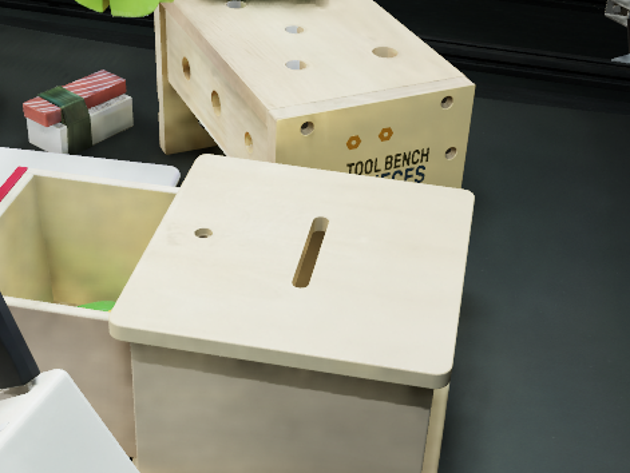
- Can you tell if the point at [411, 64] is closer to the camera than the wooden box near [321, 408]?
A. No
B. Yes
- A
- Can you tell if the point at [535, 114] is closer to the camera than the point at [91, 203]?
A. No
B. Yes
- A
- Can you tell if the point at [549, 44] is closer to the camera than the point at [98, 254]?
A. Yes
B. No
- B
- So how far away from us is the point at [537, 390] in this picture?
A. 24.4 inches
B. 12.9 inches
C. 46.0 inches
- A
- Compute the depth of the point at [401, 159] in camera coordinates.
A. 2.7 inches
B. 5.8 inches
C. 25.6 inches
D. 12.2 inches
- C
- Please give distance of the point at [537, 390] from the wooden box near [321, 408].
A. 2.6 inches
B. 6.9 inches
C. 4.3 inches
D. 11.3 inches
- B
